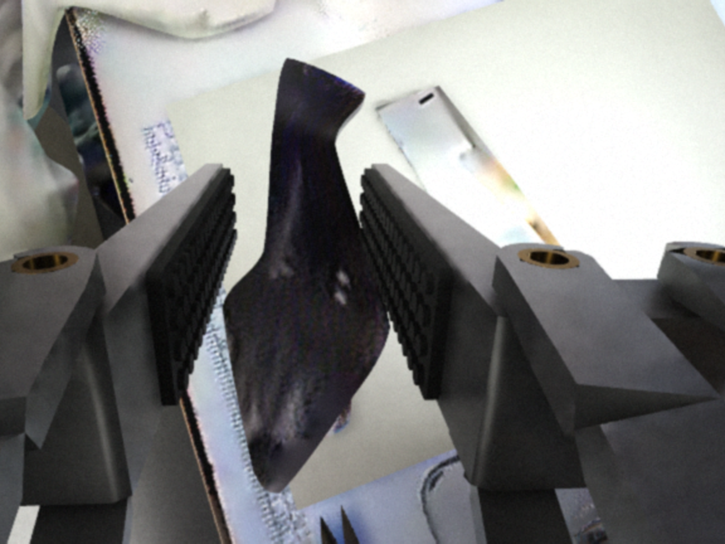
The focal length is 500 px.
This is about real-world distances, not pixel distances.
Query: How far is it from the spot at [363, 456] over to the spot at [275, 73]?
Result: I get 24.5 centimeters.
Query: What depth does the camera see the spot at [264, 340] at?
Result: 13.0 centimeters, roughly.
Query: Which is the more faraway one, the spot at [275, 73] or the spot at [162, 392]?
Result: The spot at [275, 73], by depth.
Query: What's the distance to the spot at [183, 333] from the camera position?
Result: Around 6.9 centimeters.
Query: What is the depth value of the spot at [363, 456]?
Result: 27.8 centimeters from the camera.
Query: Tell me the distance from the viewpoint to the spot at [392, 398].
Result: 28.7 centimeters or so.
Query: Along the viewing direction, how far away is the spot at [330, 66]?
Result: Depth: 32.7 centimeters.
